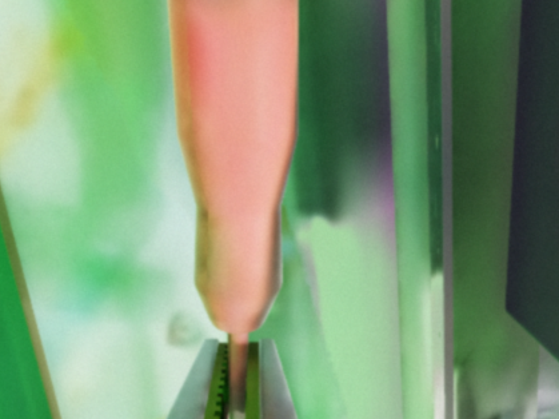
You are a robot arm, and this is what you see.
**Question:** Please give distance of pixel [512, 384] from pixel [274, 110].
(A) 252mm
(B) 133mm
**Answer:** (B) 133mm

**Question:** Please give distance of pixel [271, 292] from pixel [554, 388].
(A) 612mm
(B) 134mm
(C) 62mm
(D) 286mm
**Answer:** (B) 134mm

**Question:** Please give distance of pixel [212, 264] from pixel [511, 416].
(A) 128mm
(B) 191mm
**Answer:** (A) 128mm

**Question:** depth of pixel [511, 416]
(A) 255mm
(B) 177mm
**Answer:** (B) 177mm

**Question:** Between pixel [276, 223] and pixel [512, 384], which is nearer the lens?
(A) pixel [276, 223]
(B) pixel [512, 384]
**Answer:** (A) pixel [276, 223]

